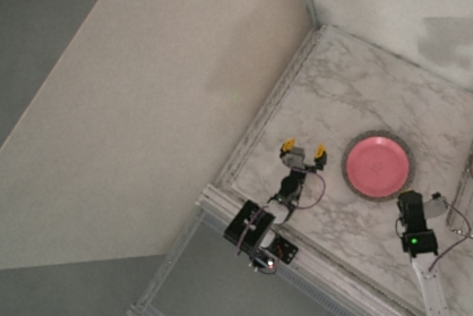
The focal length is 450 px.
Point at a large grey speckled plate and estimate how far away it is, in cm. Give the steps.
Location: (409, 152)
Opposite edges: (340, 167), (416, 167)
Apparent size = 416 − 340 = 76 px
True size ≈ 24.5 cm
Distance from the camera = focal length × true size ÷ apparent size = 450 × 24.5 ÷ 76 = 145.1 cm
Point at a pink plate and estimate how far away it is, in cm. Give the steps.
Location: (386, 163)
Opposite edges: (346, 166), (408, 166)
Apparent size = 408 − 346 = 62 px
True size ≈ 20.0 cm
Distance from the camera = focal length × true size ÷ apparent size = 450 × 20.0 ÷ 62 = 145.2 cm
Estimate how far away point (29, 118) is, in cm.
79.8
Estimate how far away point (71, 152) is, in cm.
94.0
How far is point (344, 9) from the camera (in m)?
1.508
